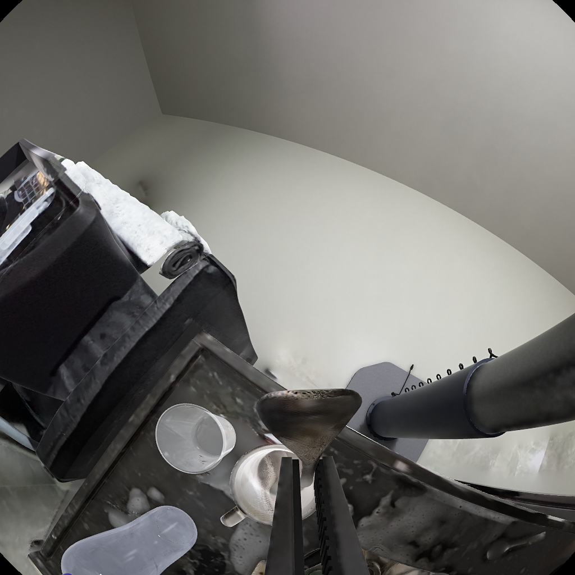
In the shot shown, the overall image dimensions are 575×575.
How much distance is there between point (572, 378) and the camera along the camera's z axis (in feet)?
0.61

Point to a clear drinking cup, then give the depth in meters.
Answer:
(196, 448), 0.284 meters

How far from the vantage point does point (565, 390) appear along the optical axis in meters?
0.20

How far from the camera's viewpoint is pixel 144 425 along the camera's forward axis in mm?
299

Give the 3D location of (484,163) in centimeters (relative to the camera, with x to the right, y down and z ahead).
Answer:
(130.6, -82.3, 131.5)

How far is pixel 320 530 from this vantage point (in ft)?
0.23

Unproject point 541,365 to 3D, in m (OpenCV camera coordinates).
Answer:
(0.362, 0.112, 0.251)

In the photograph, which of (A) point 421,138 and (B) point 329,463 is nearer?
(B) point 329,463

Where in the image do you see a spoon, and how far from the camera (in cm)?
(295,425), 8.2 cm

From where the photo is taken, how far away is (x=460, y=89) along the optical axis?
1.06 metres

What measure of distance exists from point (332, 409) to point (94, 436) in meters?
0.53

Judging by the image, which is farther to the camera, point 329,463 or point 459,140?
point 459,140

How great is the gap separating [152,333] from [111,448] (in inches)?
8.91

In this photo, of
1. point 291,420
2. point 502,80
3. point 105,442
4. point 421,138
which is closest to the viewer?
point 291,420

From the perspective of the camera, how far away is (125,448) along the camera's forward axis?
27.7cm

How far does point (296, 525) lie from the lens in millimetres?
67

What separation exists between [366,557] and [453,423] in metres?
0.33

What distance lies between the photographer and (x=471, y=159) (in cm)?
136.7

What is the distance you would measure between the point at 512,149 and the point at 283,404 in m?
1.96
